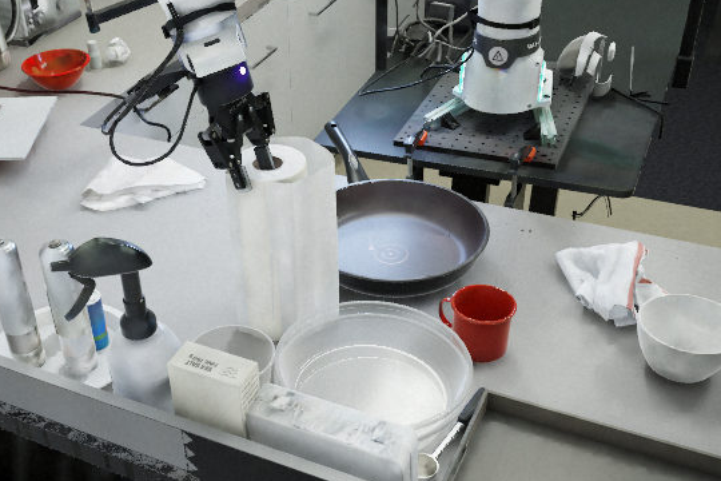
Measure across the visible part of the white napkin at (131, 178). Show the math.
True size: about 20.5 cm
Opposite edges: (85, 189), (186, 167)
Size in the image = sqrt((186 - 85)^2 + (189 - 167)^2) = 103 px
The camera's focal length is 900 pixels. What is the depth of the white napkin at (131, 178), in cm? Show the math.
Depth = focal length * true size / size in the image = 900 * 20.5 / 103 = 179.1 cm
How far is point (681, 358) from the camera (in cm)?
117.7
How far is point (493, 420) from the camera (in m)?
1.194
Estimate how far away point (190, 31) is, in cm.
109.5
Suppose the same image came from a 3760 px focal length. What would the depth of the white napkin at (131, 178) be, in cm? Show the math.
Depth = focal length * true size / size in the image = 3760 * 20.5 / 103 = 748.3 cm
